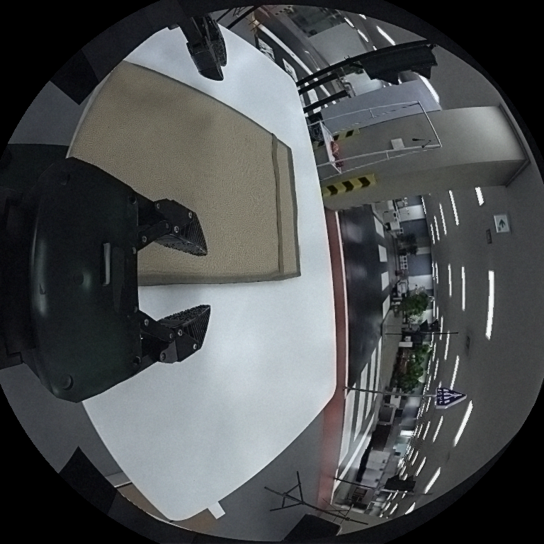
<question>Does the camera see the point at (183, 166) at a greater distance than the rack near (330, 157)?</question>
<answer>no</answer>
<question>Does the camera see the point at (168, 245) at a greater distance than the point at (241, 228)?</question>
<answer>no</answer>
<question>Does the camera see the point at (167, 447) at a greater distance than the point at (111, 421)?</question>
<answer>yes</answer>
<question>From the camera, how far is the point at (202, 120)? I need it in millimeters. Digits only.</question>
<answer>247</answer>
